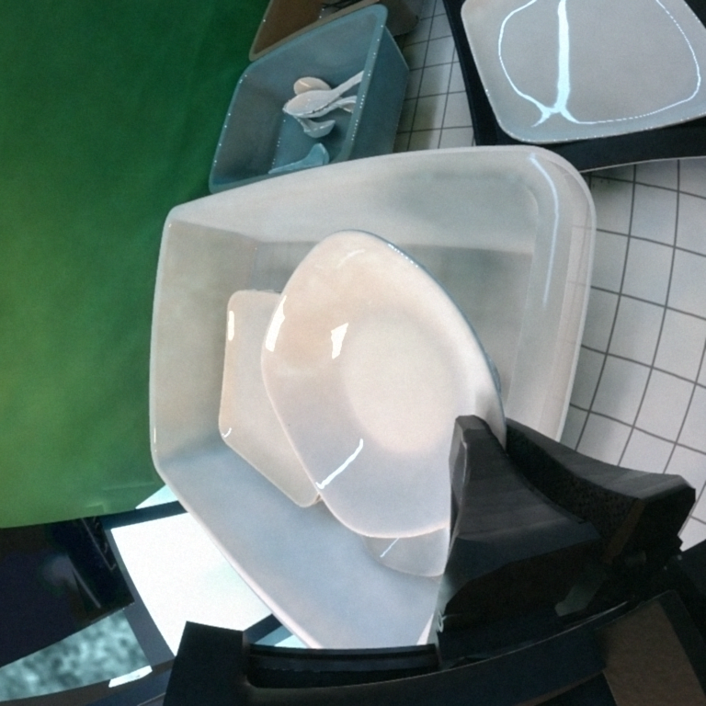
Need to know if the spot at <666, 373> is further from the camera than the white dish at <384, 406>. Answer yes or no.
Yes.
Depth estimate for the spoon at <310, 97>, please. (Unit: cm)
43.2 centimetres.
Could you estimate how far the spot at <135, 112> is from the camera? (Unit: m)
0.389 metres.
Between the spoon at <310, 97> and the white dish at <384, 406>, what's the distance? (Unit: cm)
47.5 centimetres.
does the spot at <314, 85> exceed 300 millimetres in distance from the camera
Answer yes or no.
Yes.
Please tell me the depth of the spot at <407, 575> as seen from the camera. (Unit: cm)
34.0 centimetres.
